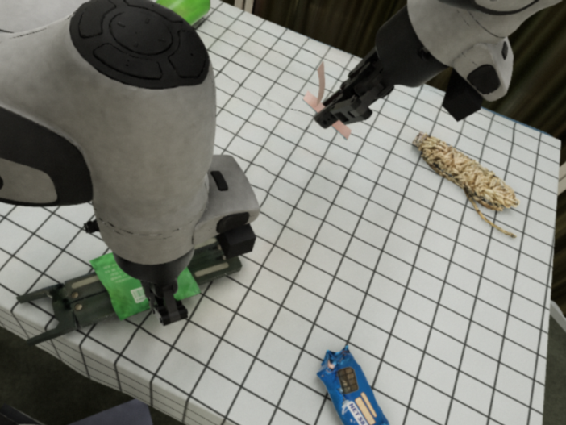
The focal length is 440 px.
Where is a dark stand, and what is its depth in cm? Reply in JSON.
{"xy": [97, 302], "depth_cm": 52.5}
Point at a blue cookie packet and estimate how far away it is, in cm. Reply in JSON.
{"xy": [337, 371], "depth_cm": 50.0}
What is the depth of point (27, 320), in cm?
52.3
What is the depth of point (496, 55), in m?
0.405
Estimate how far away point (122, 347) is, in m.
0.517
